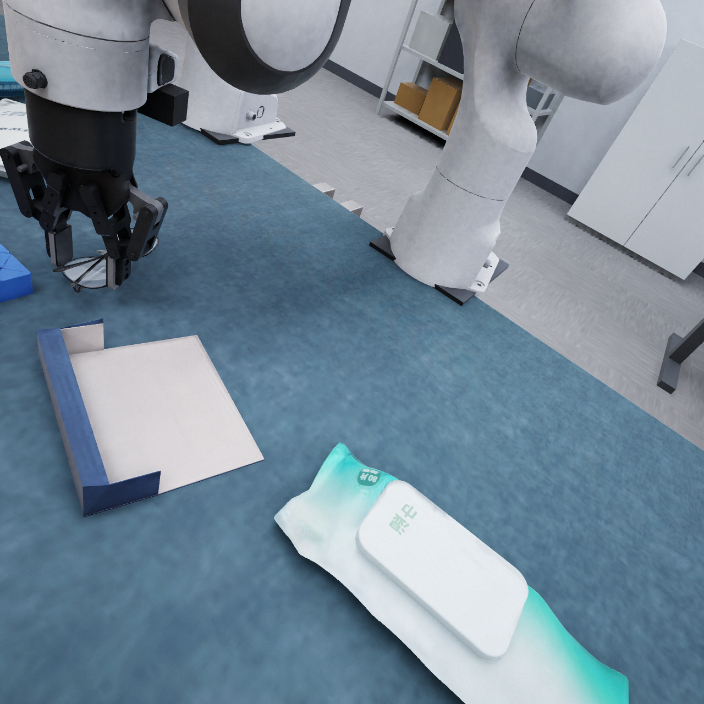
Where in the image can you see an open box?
[157, 424]

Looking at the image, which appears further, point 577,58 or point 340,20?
point 577,58

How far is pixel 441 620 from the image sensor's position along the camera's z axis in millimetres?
325

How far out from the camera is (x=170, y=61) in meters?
0.41

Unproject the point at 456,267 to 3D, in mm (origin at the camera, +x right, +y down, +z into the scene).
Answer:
(150, -122, 708)

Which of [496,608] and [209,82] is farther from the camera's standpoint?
[209,82]

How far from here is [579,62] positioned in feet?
1.68

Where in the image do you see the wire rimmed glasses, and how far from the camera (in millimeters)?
[80, 273], 473 millimeters

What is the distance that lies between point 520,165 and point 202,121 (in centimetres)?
54.3

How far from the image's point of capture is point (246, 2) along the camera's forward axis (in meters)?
0.27

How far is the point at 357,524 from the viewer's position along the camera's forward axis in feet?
1.19

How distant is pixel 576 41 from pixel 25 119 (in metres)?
0.66

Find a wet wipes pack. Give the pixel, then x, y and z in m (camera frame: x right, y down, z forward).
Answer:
[382, 565], at (0.021, 0.146, 0.337)

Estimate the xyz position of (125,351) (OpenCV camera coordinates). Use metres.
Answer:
(-0.207, -0.001, 0.450)

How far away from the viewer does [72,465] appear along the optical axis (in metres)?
0.34

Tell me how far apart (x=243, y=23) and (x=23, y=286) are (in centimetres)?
32.5

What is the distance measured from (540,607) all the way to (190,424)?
11.92 inches

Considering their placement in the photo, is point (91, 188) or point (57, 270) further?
point (57, 270)

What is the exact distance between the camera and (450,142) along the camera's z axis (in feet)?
2.12

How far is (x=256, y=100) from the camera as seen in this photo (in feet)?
2.90
